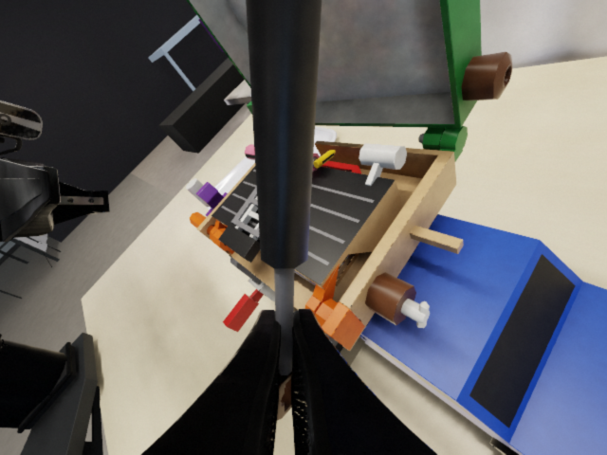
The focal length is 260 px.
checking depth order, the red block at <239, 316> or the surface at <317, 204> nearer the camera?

It looks like the surface at <317, 204> is nearer.

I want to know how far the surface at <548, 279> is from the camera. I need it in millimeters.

Roughly 150 millimeters.

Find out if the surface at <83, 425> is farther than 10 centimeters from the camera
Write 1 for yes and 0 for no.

1

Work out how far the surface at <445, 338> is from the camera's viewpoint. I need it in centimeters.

14.3 centimeters, roughly.

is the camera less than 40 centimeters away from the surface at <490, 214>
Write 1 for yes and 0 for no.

1

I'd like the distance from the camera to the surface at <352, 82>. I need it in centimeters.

About 19.8 centimeters from the camera.

